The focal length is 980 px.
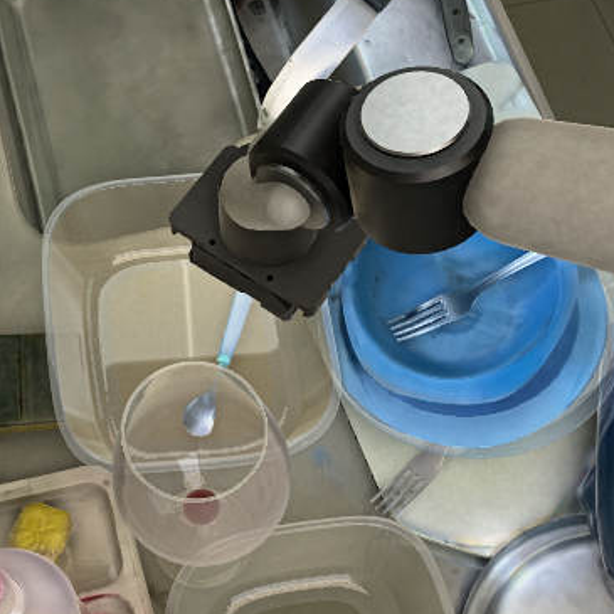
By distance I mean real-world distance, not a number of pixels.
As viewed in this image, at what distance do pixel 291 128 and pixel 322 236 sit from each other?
12.6 centimetres

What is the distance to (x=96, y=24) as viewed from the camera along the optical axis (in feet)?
3.25

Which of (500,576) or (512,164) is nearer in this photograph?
(512,164)

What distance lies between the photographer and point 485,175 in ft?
1.31

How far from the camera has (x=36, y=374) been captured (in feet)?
2.37

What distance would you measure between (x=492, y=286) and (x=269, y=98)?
0.745 ft

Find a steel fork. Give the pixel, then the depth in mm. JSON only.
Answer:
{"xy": [458, 300], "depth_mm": 740}

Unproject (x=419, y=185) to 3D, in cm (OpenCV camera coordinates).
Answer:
(4.5, -4.9, 39.9)

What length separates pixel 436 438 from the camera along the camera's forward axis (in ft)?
2.24

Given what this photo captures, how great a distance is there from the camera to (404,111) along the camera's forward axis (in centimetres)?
40.9

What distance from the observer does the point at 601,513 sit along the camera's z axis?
681 millimetres

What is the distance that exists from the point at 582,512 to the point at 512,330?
0.474 ft

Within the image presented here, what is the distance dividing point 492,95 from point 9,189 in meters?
0.43

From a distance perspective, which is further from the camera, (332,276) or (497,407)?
(497,407)

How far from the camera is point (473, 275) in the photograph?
0.76 metres

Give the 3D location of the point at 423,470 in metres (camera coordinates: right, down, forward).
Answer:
(0.087, 0.122, 0.730)

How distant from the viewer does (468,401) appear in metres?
0.67

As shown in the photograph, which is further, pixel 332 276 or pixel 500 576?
pixel 500 576
